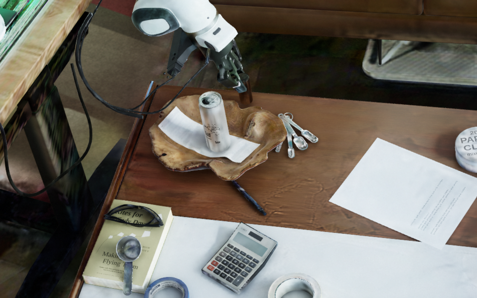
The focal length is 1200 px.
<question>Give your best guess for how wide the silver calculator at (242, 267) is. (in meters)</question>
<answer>~0.14 m.</answer>
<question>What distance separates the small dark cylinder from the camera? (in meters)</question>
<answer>~2.84 m.</answer>
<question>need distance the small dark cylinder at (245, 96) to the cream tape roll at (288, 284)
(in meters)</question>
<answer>~0.55 m.</answer>
